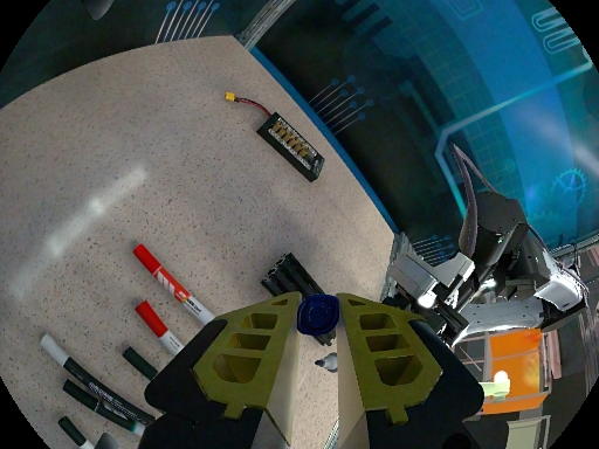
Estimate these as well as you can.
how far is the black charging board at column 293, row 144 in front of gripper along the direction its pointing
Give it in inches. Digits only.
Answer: 14.1
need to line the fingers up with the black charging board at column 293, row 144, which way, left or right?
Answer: left
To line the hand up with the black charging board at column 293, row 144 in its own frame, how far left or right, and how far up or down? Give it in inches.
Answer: 1.7 to the left and 0.9 up
